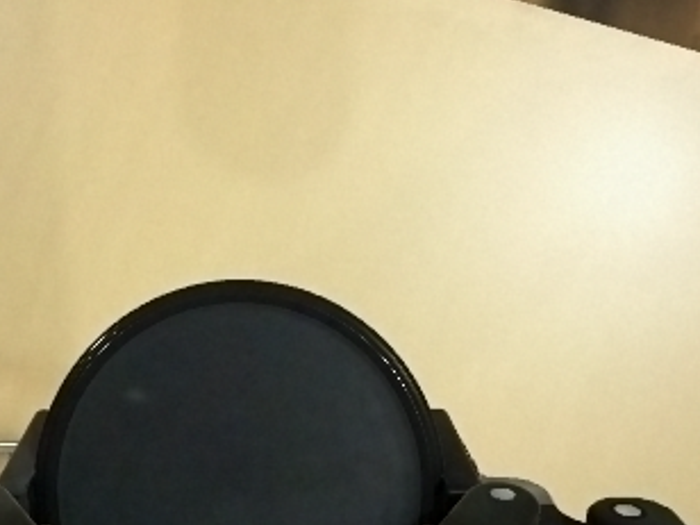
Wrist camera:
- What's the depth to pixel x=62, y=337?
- approximately 41.6 cm
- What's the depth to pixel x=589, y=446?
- approximately 42.2 cm
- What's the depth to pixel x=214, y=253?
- approximately 42.6 cm
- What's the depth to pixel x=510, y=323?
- approximately 42.9 cm
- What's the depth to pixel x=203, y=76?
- approximately 43.9 cm
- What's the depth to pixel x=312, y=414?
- approximately 17.1 cm
